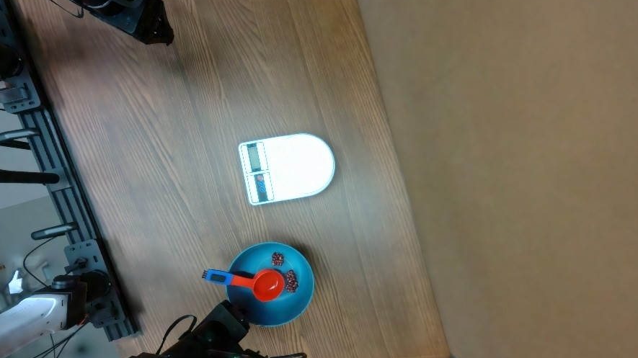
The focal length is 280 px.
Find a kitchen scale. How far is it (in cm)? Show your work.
Pixel: (293, 160)
Edges: (243, 174), (334, 159)
Size in the image = sqrt((334 - 243)**2 + (174 - 159)**2) = 92 px
Actual size ~ 22.3 cm
Depth = focal length * actual size / size in the image = 280 * 22.3 / 92 = 67.9 cm
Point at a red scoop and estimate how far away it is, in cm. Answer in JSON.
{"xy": [264, 284], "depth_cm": 58.5}
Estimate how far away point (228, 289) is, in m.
0.53
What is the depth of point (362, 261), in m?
0.74
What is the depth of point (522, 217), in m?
0.35
